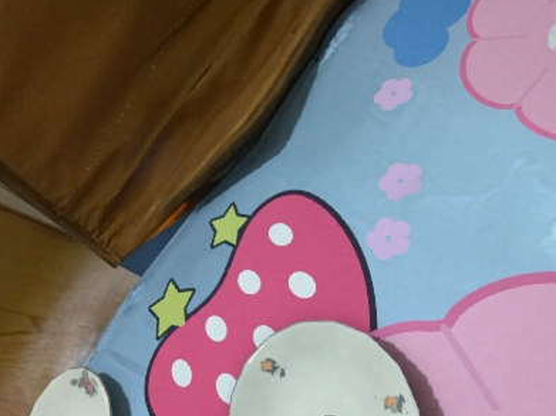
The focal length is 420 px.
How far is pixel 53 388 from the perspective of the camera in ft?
1.15

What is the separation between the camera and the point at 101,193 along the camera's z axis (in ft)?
1.27

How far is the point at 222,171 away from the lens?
36.0 centimetres

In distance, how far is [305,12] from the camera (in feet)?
1.34

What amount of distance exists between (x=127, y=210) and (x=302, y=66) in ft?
0.68

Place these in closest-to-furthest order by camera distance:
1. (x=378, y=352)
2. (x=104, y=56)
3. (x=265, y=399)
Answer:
(x=378, y=352)
(x=265, y=399)
(x=104, y=56)

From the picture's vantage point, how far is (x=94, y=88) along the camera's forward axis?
0.38m

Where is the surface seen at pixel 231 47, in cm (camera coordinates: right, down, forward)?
(-4.5, -15.2, 40.1)

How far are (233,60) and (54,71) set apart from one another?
0.16m

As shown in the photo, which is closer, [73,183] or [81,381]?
[81,381]

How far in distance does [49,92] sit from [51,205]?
101 mm

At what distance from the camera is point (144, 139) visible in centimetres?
39.0

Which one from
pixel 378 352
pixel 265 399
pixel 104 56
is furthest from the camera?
pixel 104 56

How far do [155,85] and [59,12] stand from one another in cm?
9.7

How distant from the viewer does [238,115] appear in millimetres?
364

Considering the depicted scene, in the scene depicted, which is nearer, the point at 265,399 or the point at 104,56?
the point at 265,399

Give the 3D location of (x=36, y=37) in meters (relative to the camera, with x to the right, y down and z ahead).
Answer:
(-0.198, -0.139, 0.335)

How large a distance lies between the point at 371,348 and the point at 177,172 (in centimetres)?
23.6

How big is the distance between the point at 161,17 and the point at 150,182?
6.15 inches

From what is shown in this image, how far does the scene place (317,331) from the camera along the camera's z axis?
25.2 cm

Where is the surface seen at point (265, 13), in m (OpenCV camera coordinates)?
(-0.013, -0.188, 0.413)

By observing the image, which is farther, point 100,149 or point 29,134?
point 100,149

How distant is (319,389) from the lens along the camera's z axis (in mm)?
248
